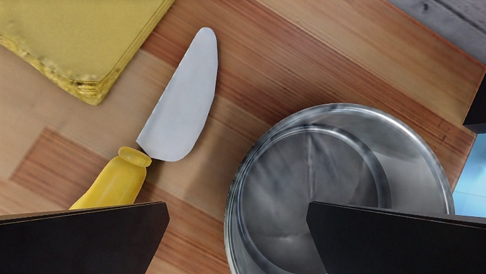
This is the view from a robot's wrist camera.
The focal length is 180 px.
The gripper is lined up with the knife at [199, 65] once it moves 0.02 m left and 0.06 m up.
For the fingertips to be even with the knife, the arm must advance 0.04 m.
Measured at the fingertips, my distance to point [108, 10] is 0.12 m.
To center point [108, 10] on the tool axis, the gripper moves 0.07 m left and 0.09 m up.
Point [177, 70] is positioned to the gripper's left.
